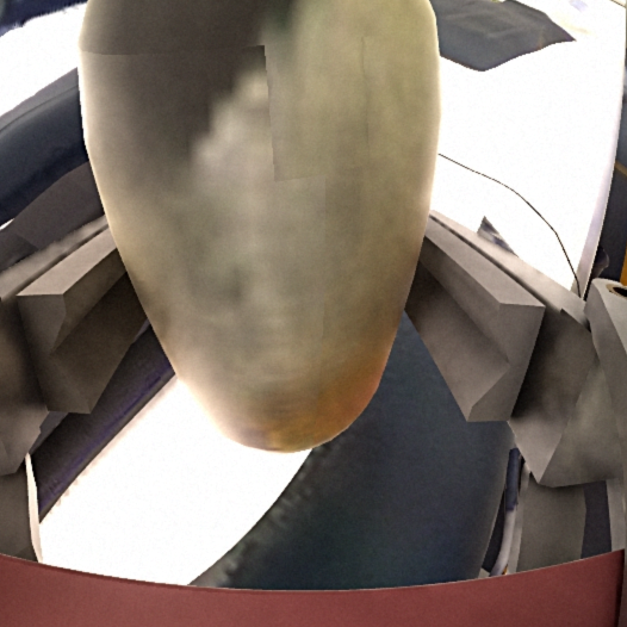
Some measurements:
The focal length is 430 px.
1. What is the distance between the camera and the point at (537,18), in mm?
688 mm
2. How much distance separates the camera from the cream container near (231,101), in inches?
1.5 in
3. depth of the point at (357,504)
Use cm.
15.6 cm
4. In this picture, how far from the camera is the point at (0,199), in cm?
23.5 cm
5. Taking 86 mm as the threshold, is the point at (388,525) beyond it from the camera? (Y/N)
Y
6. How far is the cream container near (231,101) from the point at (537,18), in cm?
101.0 cm
